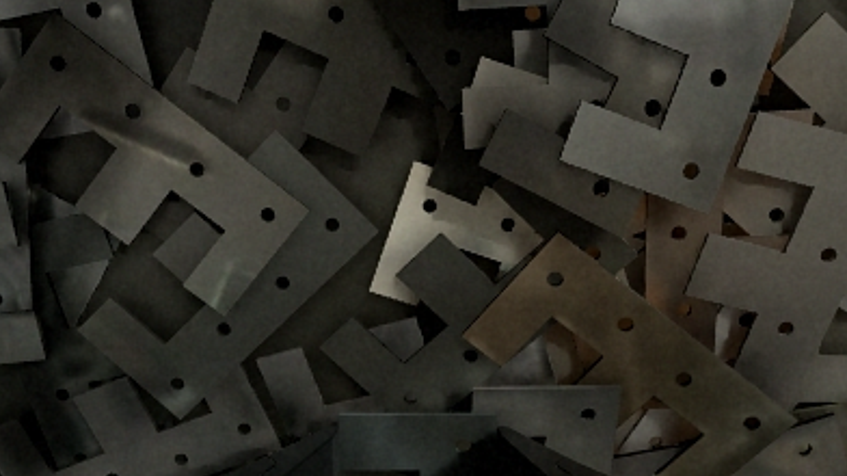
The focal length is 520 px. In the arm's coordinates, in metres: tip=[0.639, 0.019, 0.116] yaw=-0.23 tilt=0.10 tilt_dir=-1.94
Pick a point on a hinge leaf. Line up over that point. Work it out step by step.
Hinge leaf: pixel (811, 288)
Going straight down, the gripper lands at: (423, 395)
Gap right in the image ≈ 0.125 m
Gap up in the image ≈ 0.045 m
Image right, in the arm's axes = (cos(yaw), sin(yaw)) = (cos(-0.23), sin(-0.23)) = (0.974, -0.228)
Image up, in the arm's axes = (-sin(yaw), cos(yaw)) = (0.228, 0.974)
Move = gap right · image right + gap up · image up = 0.125 · (0.974, -0.228) + 0.045 · (0.228, 0.974) = (0.132, 0.015) m
Target = tip + move = (0.639, 0.019) + (0.132, 0.015) = (0.771, 0.034) m
Length of the move = √(0.132² + 0.015²) = 0.133 m
Lined up to begin with (within 0.02 m)? 0.133 ≥ 0.02, so no
